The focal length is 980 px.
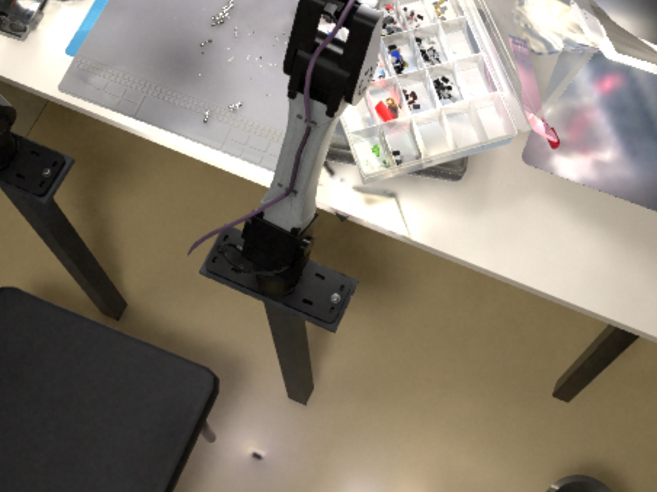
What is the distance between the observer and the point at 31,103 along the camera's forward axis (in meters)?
2.393

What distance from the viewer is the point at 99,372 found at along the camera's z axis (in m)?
1.674

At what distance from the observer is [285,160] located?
1179 millimetres

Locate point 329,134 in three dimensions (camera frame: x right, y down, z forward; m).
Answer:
(0.001, -0.134, 1.160)

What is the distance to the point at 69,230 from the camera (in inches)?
68.77

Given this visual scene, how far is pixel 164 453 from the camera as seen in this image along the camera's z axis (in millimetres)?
1626

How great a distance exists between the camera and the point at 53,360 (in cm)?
168.2

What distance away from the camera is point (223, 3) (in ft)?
5.041

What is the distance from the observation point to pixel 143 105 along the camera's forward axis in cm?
148.1

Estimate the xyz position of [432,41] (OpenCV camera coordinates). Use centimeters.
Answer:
(15.2, -29.9, 140.7)
